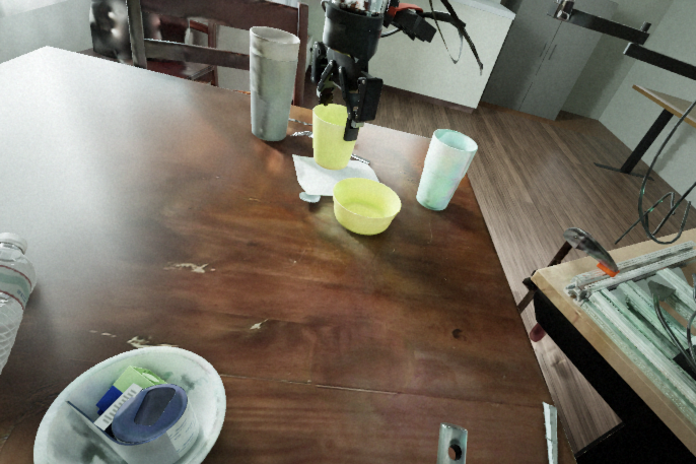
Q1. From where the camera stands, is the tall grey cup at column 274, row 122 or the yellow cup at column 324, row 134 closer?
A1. the yellow cup

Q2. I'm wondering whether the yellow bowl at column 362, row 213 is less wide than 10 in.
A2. yes

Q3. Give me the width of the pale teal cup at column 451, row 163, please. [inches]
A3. 3.0 in

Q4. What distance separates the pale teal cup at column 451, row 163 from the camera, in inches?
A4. 27.2 in

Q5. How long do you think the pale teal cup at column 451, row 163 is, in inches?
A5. 6.2 in

